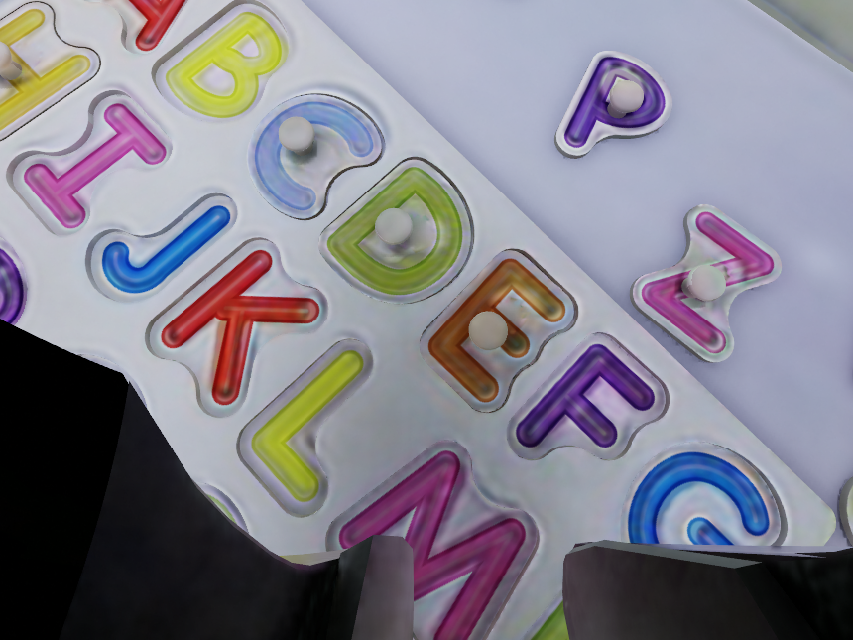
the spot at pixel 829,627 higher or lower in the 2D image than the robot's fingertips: Lower
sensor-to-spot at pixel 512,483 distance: 0.147 m
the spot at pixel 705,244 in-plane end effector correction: Right: 0.079 m, up: 0.029 m
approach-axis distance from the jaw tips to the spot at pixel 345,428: 0.061 m
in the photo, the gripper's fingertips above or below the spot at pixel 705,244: Below
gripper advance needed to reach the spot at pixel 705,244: 0.093 m
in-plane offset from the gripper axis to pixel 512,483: Right: 0.013 m, down: 0.032 m
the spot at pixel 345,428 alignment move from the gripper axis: Left: 0.034 m, down: 0.018 m
